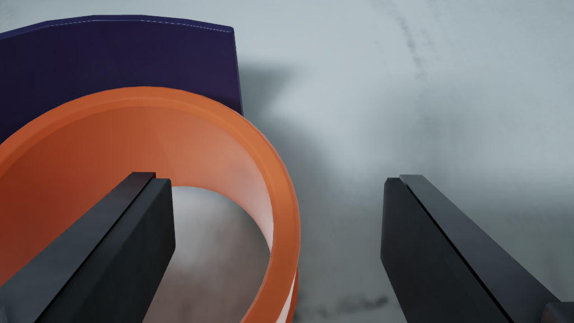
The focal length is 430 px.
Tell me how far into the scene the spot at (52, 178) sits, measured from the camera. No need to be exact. 11 cm.
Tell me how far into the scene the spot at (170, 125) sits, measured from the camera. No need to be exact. 11 cm.
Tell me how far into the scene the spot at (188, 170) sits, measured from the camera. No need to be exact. 14 cm.
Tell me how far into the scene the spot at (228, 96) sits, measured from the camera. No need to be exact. 13 cm.
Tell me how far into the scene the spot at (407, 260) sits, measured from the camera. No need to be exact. 6 cm.
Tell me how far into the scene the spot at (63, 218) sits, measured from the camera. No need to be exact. 12 cm.
